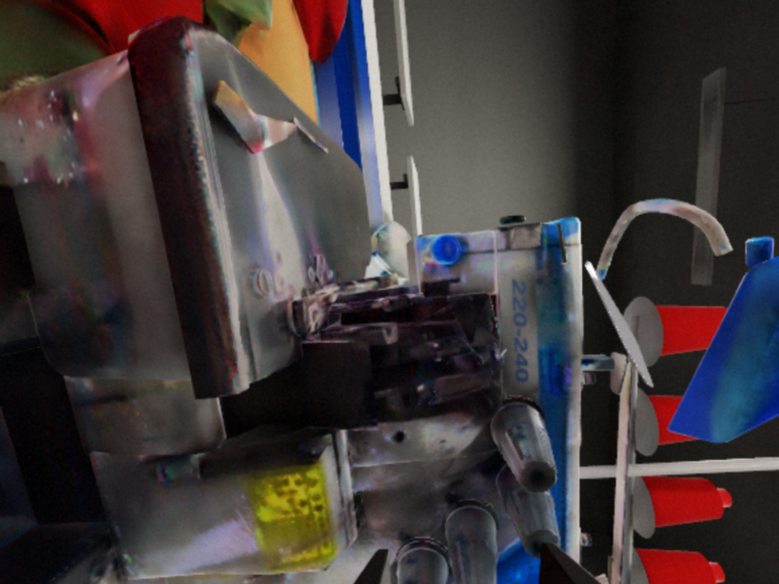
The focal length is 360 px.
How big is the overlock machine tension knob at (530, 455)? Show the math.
Actual size ≈ 4.3 cm
Edge pixels: (505, 404), (548, 490)
Apparent size = sqrt((548 - 505)^2 + (490 - 404)^2) = 96 px
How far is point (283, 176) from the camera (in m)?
0.150
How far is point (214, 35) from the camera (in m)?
0.112
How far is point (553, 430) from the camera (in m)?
0.186
